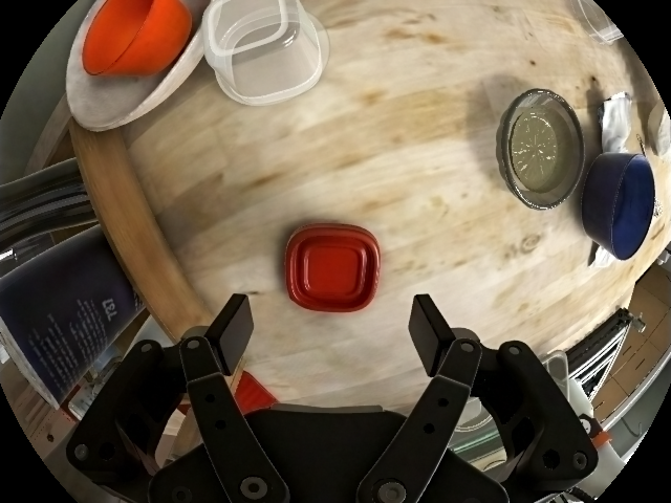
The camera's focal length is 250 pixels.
Is the clear plastic container located at [254, 71] less than 30 centimeters from the gripper's fingertips?
yes
Find the gripper displacement, left-right and up-down in the camera view, that aligns it with the blue bowl located at [608, 203]. Answer in centimetres.
right: 23.6 and up: 6.7
Along the approach direction, how far must the gripper still advance to reach the orange-red container located at [152, 45] in centimetres?
0.7
How far left/right, up/down and in/out from the fingertips is the small dish located at [541, 132] in centimetres?
right: 16.4, up: 11.1 and forward: 4.3
